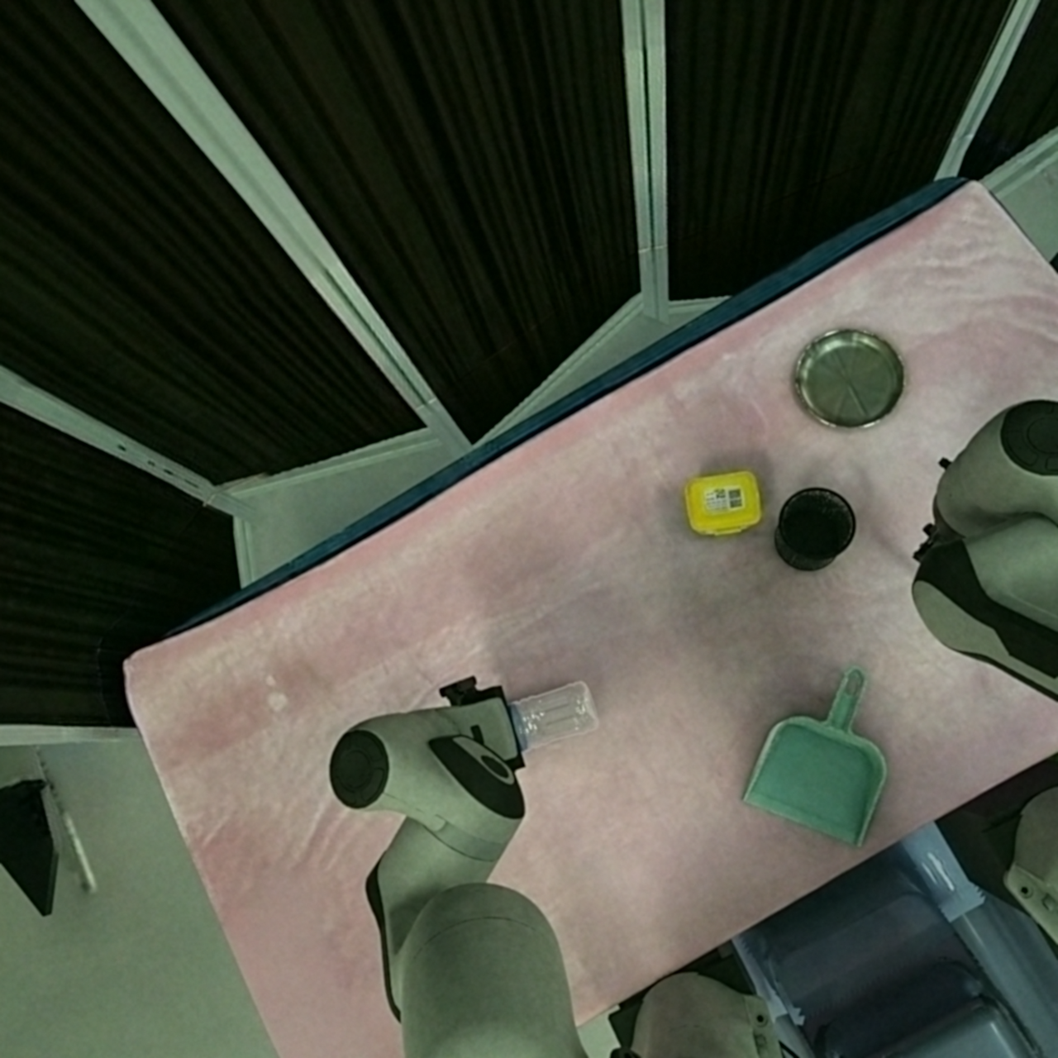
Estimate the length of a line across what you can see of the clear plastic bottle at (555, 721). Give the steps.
True size ≈ 6.0 cm
Edges: (546, 692), (561, 738)
Size in the image = sqrt((561 - 546)^2 + (738 - 692)^2) = 48 px
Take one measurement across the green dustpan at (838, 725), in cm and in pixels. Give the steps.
True size ≈ 20.5 cm
Edges: (800, 823), (862, 667)
Size in the image = sqrt((862 - 800)^2 + (823 - 667)^2) = 168 px
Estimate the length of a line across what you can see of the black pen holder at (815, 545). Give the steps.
True size ≈ 8.8 cm
Edges: (786, 501), (838, 554)
Size in the image = sqrt((838 - 786)^2 + (554 - 501)^2) = 74 px
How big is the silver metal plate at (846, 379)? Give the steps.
True size ≈ 14.0 cm
Edges: (795, 378), (905, 378)
Size in the image = 905 - 795 = 110 px
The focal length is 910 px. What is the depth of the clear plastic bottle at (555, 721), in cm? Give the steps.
Distance = focal length * true size / size in the image = 910 * 6.0 / 48 = 113.8 cm
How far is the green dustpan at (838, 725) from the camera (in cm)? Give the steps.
Distance = focal length * true size / size in the image = 910 * 20.5 / 168 = 111.0 cm
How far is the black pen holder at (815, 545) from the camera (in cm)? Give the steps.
Distance = focal length * true size / size in the image = 910 * 8.8 / 74 = 108.2 cm
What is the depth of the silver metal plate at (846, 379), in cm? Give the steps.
Distance = focal length * true size / size in the image = 910 * 14.0 / 110 = 115.8 cm
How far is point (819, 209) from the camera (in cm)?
161.5
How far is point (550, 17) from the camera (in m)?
1.105
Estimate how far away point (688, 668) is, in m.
1.181
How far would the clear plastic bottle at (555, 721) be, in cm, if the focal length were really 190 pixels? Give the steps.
Distance = focal length * true size / size in the image = 190 * 6.0 / 48 = 23.8 cm
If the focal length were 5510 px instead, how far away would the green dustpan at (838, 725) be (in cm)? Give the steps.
Distance = focal length * true size / size in the image = 5510 * 20.5 / 168 = 672.4 cm
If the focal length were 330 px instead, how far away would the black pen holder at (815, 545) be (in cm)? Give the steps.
Distance = focal length * true size / size in the image = 330 * 8.8 / 74 = 39.2 cm
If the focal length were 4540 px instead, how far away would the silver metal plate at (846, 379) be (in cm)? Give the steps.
Distance = focal length * true size / size in the image = 4540 * 14.0 / 110 = 577.8 cm
